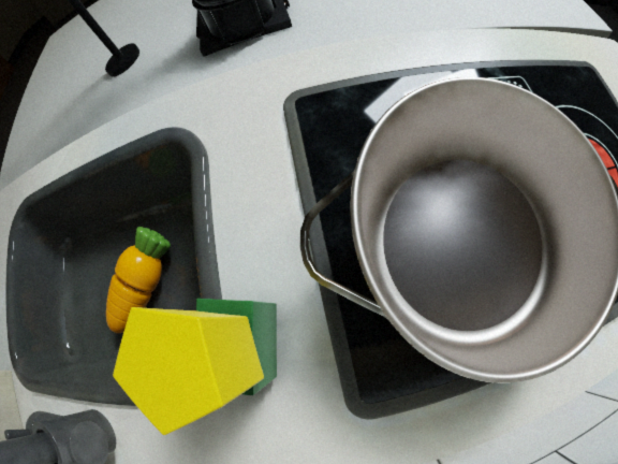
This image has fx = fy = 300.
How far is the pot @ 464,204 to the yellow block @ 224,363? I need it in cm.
roughly 13.3 cm
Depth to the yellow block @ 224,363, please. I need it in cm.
roughly 8.1 cm
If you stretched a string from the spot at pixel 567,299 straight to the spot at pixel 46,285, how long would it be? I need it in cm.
roughly 40.7 cm
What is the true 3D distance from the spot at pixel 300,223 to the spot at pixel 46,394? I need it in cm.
roughly 24.5 cm
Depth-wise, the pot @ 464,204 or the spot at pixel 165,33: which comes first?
the pot @ 464,204
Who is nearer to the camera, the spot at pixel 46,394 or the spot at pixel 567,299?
the spot at pixel 567,299
